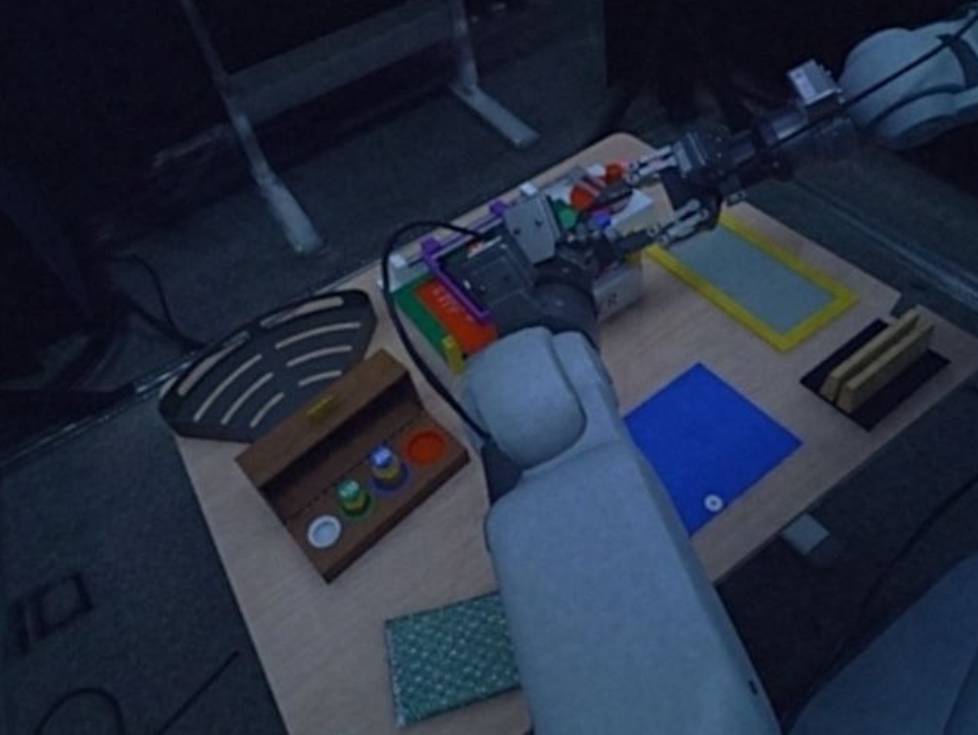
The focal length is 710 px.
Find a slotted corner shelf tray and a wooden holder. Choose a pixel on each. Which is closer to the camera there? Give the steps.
Slotted corner shelf tray: pixel (293, 375), depth ≈ 91.4 cm
Wooden holder: pixel (901, 365), depth ≈ 75.1 cm
Compare the depths: 75.1 < 91.4
Answer: wooden holder
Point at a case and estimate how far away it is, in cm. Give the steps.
Location: (375, 389)
Edges: (280, 522), (427, 412)
Size in the image = √((427 − 280)² + (522 − 412)²) = 184 px
True size ≈ 19.4 cm
Depth = focal length × true size ÷ size in the image = 710 × 19.4 ÷ 184 = 74.9 cm
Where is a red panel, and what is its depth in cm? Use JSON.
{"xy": [464, 326], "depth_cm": 84.2}
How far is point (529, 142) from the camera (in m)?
2.109
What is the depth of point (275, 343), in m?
0.958
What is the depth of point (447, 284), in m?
0.868
